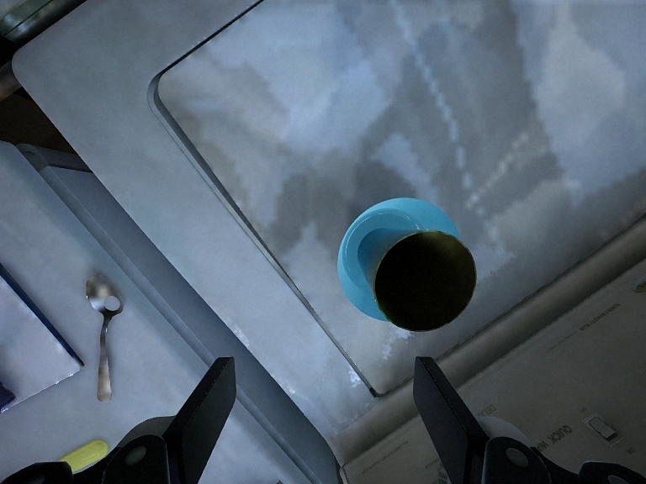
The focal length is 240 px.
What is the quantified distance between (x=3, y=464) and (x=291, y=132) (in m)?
0.499

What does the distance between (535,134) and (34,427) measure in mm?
652

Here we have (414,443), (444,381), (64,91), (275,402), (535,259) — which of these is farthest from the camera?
(275,402)

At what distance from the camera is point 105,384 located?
267 mm

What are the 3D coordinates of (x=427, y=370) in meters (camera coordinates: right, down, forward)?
(0.040, 0.050, 0.091)

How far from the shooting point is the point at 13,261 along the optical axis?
243 millimetres

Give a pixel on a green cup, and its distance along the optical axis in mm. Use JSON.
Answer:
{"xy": [425, 286], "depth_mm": 221}

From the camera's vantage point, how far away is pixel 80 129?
0.229 meters

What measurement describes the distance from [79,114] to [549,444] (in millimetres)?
544

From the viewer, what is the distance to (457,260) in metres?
0.187

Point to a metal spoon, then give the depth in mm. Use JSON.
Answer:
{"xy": [94, 294], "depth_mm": 246}

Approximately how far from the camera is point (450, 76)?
0.801ft

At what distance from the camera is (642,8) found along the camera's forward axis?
0.856ft

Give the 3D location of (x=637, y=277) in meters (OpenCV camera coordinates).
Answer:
(0.362, 0.041, 0.274)

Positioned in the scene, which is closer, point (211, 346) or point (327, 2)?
point (327, 2)

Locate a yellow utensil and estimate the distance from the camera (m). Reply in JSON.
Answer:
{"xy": [95, 451], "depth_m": 0.274}

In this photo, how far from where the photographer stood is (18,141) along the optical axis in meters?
1.011

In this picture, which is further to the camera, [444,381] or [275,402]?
[275,402]

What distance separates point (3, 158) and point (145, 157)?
132 mm

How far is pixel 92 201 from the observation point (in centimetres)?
28.6
